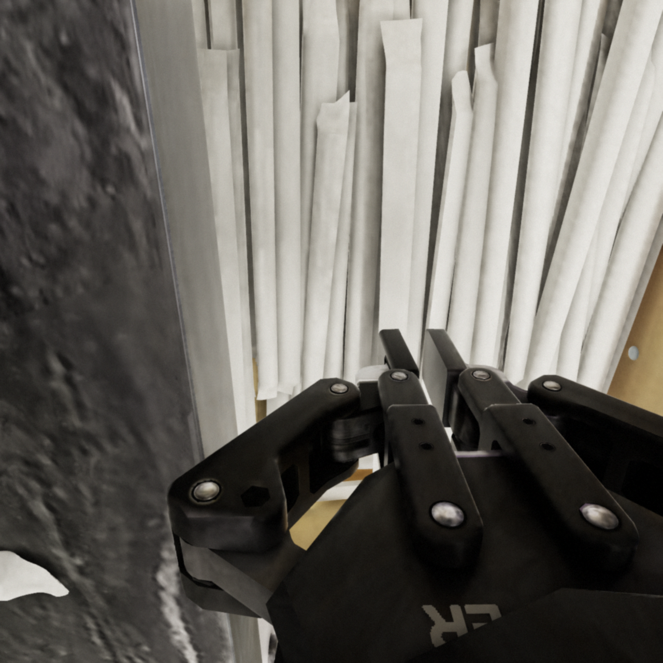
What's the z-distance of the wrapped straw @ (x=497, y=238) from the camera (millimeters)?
205 millimetres

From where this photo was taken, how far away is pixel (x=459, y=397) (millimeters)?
130 millimetres

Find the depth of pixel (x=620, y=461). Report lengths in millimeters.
108 millimetres

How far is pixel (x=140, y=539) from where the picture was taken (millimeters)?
134 millimetres

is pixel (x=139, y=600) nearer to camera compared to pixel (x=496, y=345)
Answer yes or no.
yes

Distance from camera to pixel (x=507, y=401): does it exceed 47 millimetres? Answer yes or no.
yes

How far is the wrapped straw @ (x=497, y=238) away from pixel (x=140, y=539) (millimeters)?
187 millimetres

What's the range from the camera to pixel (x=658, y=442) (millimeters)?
100 millimetres

